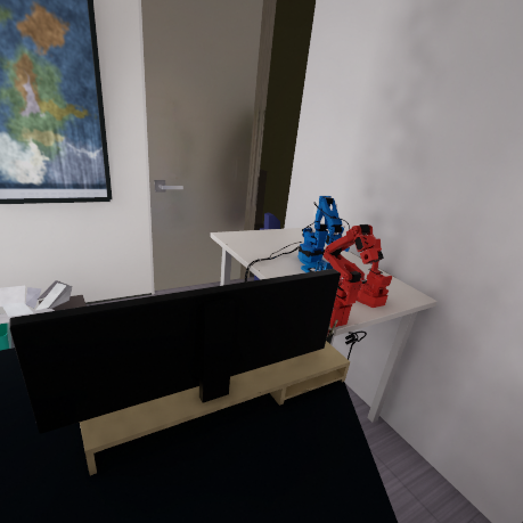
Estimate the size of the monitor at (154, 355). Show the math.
Actual size ≈ 61.0 cm
Opposite edges: (23, 376), (329, 328)
Size in the image = √((329 − 23)² + (376 − 328)²) = 310 px
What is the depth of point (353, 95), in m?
1.69
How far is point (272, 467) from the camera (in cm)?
70.0
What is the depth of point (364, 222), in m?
1.75
